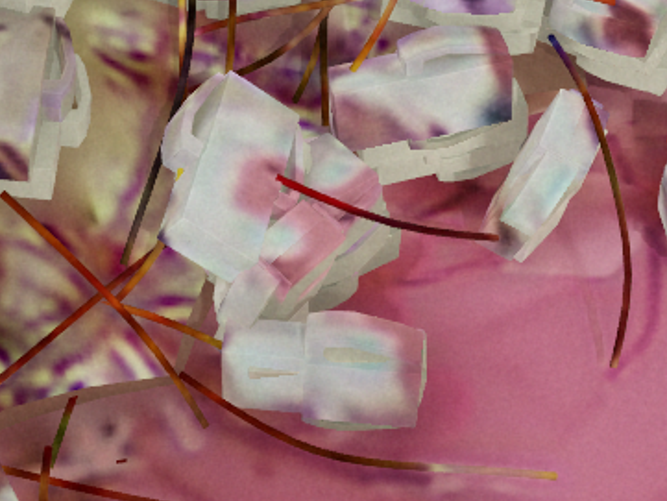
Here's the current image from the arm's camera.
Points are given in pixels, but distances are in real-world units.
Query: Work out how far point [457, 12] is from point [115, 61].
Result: The distance separating point [457, 12] and point [115, 61] is roughly 5.2 centimeters.
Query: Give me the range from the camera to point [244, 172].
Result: The estimated depth of point [244, 172] from the camera is 23.6 centimeters.
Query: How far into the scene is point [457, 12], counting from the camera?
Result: Point [457, 12] lies at roughly 25.6 centimeters from the camera.
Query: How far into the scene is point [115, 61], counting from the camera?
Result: The distance between the lens and point [115, 61] is 25.3 centimeters.
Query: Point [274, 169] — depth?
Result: Seen from the camera, point [274, 169] lies at a depth of 24.0 centimeters.
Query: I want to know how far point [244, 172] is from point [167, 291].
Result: A straight line from point [244, 172] to point [167, 291] would be 2.3 centimeters long.
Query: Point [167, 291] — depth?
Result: From the look of it, point [167, 291] is 24.6 centimeters from the camera.
